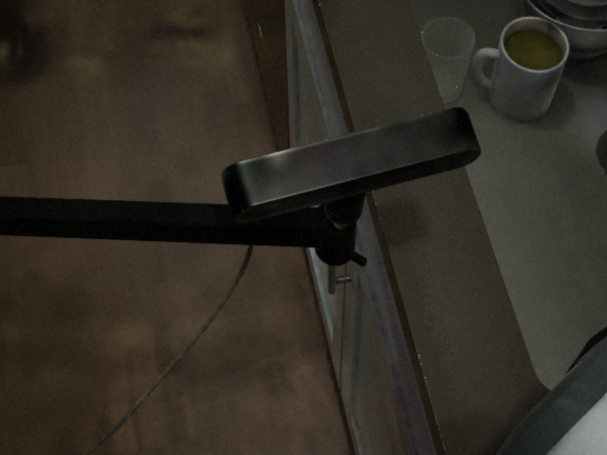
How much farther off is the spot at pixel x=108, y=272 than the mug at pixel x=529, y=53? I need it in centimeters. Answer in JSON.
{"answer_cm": 73}
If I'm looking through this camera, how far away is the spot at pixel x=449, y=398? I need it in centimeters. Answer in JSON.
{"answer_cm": 92}
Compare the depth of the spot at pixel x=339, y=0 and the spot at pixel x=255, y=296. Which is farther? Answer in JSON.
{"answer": "spot at pixel x=255, y=296"}
